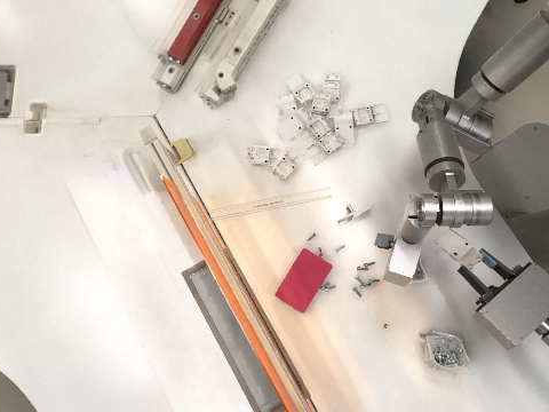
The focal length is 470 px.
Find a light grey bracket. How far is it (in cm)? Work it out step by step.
Pixel: (287, 166)
Opposite edges: (279, 174), (300, 150)
Span in the image = sqrt((300 - 279)^2 + (174 - 150)^2) = 32 px
True span: about 8.4 cm
Distance = focal length * true span / span in the image = 470 * 8.4 / 32 = 123.4 cm
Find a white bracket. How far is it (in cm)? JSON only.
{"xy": [328, 89], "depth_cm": 118.1}
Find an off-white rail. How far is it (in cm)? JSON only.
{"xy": [225, 82], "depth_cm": 115.7}
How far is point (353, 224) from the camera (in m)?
1.139
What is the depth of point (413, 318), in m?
1.089
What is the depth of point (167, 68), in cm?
122.5
